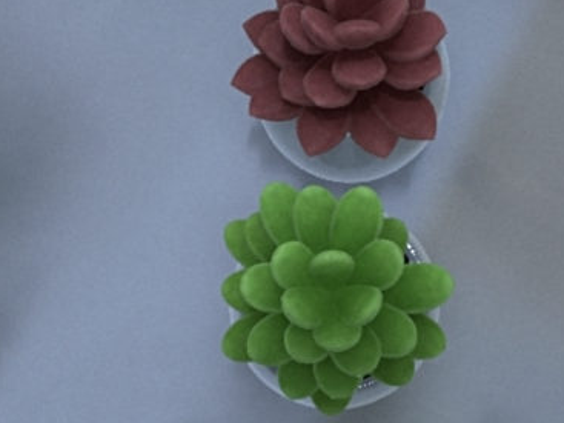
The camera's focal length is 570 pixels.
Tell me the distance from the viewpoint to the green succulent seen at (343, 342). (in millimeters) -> about 127 millimeters
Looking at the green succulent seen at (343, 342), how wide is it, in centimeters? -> about 5.5 centimeters
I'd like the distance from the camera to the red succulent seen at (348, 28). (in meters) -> about 0.139 meters
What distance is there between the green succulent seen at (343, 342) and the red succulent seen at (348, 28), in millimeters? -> about 76 millimeters
